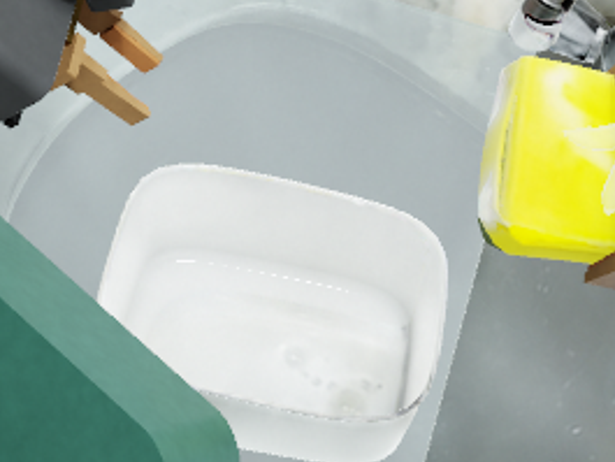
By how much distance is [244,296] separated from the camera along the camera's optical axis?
3.828 feet

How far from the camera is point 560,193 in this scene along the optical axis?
2.398ft

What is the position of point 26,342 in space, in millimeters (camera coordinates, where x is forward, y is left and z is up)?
(486, 68, -27)

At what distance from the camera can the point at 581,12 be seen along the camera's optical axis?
1238 millimetres

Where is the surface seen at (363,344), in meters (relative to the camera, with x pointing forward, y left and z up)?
(1.158, -0.032, -0.065)

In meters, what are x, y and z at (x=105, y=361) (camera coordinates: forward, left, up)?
(0.495, 0.050, -0.032)

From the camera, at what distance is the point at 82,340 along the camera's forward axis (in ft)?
1.630

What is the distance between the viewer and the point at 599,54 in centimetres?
128.6

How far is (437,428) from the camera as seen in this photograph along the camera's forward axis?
4.326 ft

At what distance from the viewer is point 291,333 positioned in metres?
1.157

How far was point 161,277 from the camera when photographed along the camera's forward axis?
1.167 meters

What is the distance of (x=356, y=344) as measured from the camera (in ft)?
3.799
